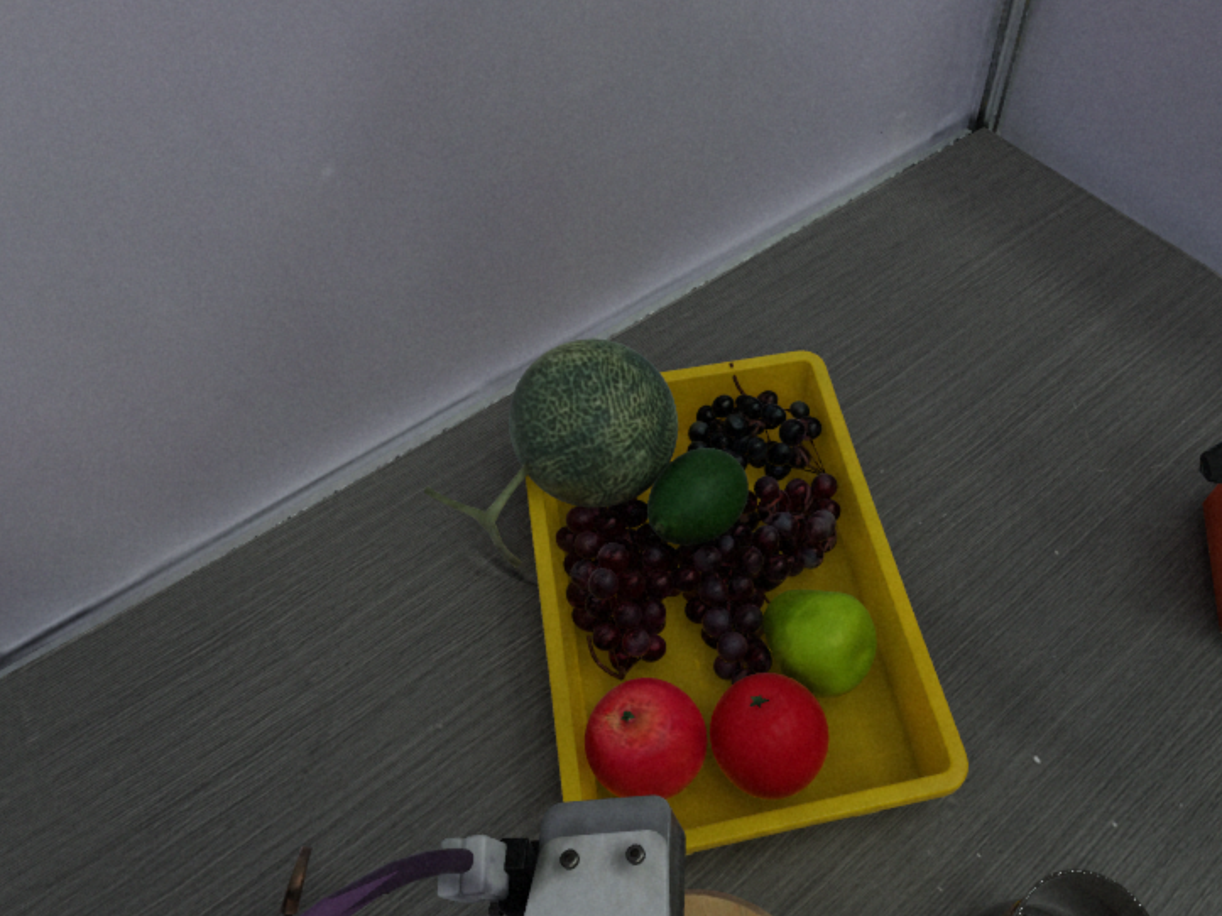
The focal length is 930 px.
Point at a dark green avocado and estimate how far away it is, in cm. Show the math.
Position in the image: (712, 502)
Edge pixels: (659, 536), (735, 459)
Span in the image = √((735 - 659)² + (536 - 459)²) = 108 px
Actual span ≈ 8.0 cm
Depth = focal length × actual span / span in the image = 930 × 8.0 / 108 = 68.9 cm
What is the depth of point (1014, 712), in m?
0.67
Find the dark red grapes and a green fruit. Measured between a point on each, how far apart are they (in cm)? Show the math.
Dark red grapes: at (587, 588), depth ≈ 66.7 cm
Green fruit: at (810, 632), depth ≈ 61.8 cm
Offset in the image plane ≈ 15.8 cm
Depth offset = 66.7 - 61.8 = 4.9 cm
Straight-line distance = √(offset in the image plane² + depth offset²) = √(15.8² + 4.9²) = 16.5 cm
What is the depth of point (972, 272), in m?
0.91
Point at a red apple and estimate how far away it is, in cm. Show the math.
Position in the image: (626, 730)
Edge pixels: (584, 738), (706, 738)
Span in the image = 706 - 584 = 122 px
Actual span ≈ 7.7 cm
Depth = focal length × actual span / span in the image = 930 × 7.7 / 122 = 58.7 cm
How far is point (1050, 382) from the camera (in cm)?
83.6
